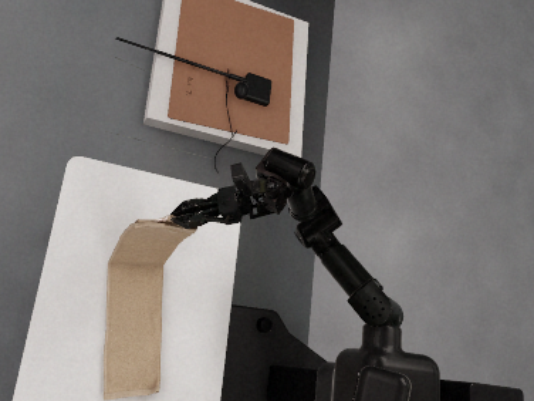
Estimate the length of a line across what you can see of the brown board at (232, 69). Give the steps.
Real span ≈ 68.7 cm
Edge pixels: (173, 62), (292, 76)
Span in the image = √((292 − 173)² + (76 − 62)²) = 120 px
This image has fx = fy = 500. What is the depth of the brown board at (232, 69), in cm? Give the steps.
Depth = focal length × real span ÷ span in the image = 500 × 68.7 ÷ 120 = 286.2 cm
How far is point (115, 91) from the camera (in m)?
2.54
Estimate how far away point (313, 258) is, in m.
2.77
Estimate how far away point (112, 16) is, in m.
2.63
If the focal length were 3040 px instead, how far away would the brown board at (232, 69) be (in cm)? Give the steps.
Depth = focal length × real span ÷ span in the image = 3040 × 68.7 ÷ 120 = 1740.4 cm
